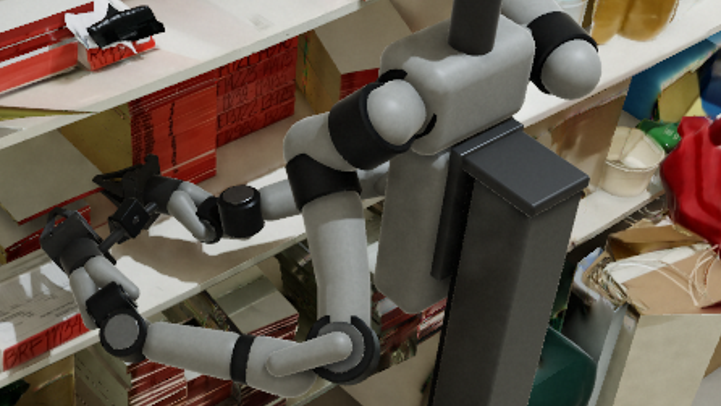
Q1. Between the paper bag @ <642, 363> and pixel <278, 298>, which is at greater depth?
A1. Probably the paper bag @ <642, 363>.

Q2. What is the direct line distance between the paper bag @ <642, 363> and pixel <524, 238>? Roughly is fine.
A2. About 4 feet.

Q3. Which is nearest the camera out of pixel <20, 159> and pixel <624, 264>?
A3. Pixel <20, 159> is closest.

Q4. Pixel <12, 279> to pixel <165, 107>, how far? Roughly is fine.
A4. About 1 foot apart.

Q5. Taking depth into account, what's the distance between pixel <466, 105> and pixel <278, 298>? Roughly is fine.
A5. ~2 feet

